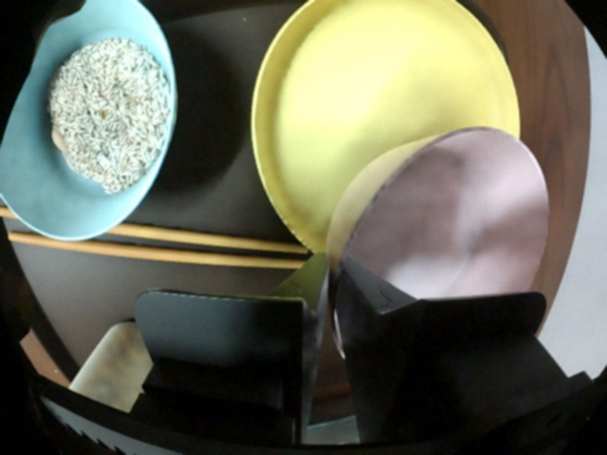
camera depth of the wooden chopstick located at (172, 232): 15.4 cm.
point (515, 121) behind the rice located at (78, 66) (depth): 4.8 cm.
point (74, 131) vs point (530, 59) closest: Point (74, 131).
